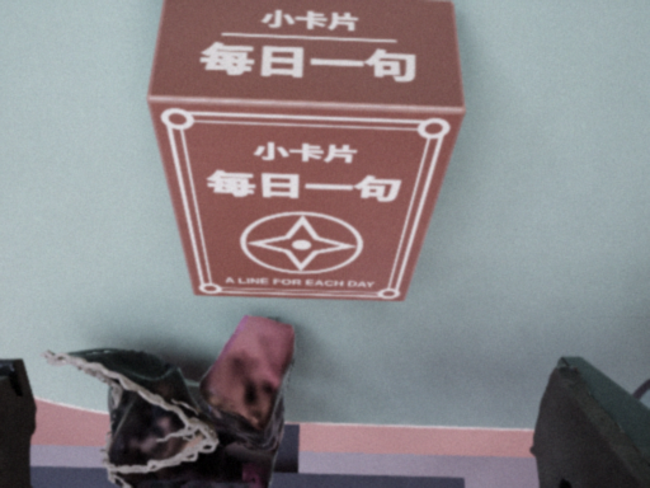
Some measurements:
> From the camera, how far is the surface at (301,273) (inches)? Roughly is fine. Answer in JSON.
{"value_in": 5}
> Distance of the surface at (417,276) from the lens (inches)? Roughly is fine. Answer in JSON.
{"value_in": 7}
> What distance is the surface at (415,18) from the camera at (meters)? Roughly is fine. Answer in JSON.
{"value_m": 0.10}
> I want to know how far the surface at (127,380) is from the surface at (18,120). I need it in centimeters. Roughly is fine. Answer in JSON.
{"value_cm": 7}
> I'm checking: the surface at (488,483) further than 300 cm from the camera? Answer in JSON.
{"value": false}
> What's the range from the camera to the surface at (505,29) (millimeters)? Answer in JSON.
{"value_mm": 107}
